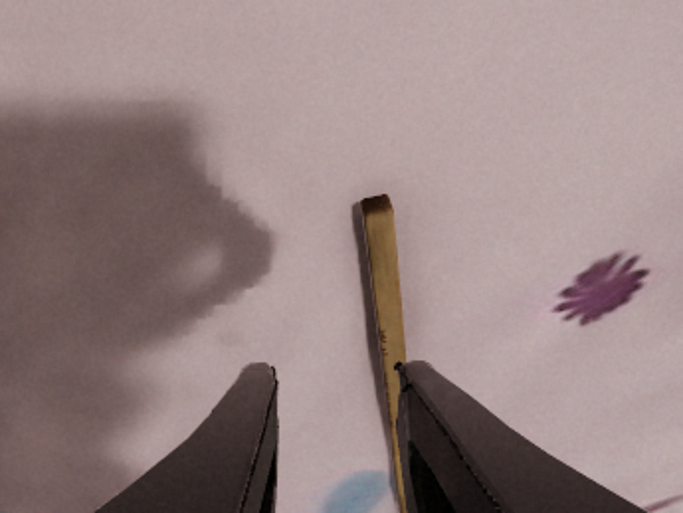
Could you check if the point at (28, 266) is closer to the camera than 7 cm?
=> No.
Which has the larger depth value, the point at (567, 452) or the point at (212, 232)?
=> The point at (567, 452).
Measure the straight-line distance from the point at (28, 266) to the point at (567, 452).
=> 19.9 cm.
What's farther from the viewpoint: the point at (406, 478) or the point at (626, 353)?
=> The point at (626, 353).
What is the depth value of the point at (16, 444)?
=> 17.1 cm.
What's the camera depth reading for the point at (139, 436)?
=> 18.3 cm.
